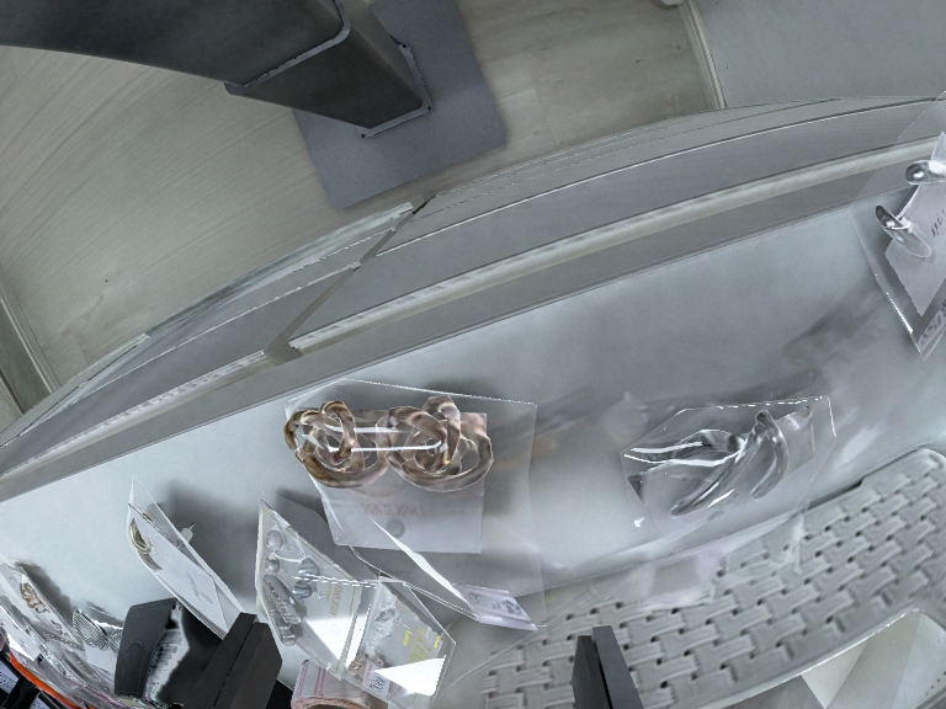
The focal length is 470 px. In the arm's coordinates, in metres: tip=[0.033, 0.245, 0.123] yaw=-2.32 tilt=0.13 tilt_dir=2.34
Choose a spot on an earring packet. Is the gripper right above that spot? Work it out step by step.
Earring packet: at (386, 656)
Where the gripper would land: (433, 529)
Error right in the picture ≈ -0.017 m
Error up in the picture ≈ -0.049 m
Picture right, in the arm's axes = (cos(yaw), sin(yaw)) = (cos(-2.32), sin(-2.32)) = (-0.681, -0.732)
Picture up, in the arm's axes = (-sin(yaw), cos(yaw)) = (0.732, -0.681)
Move = error right * picture right + error up * picture up = -0.017 * (-0.681, -0.732) + (-0.049) * (0.732, -0.681) = (-0.024, 0.046) m
New position = tip + move = (0.033, 0.245) + (-0.024, 0.046) = (0.009, 0.291) m
Length of the move = sqrt((-0.024)^2 + 0.046^2) = 0.052 m
Lined up (within 0.02 m)? 0.052 >= 0.02, so no
